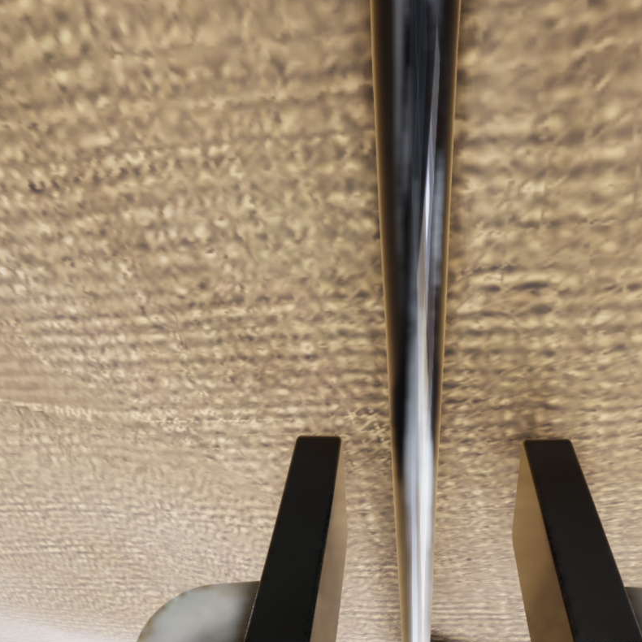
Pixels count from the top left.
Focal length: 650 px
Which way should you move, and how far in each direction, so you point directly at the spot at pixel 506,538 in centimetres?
Right 1.5 cm, then down 2.6 cm
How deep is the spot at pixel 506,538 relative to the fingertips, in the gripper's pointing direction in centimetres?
1.5 cm
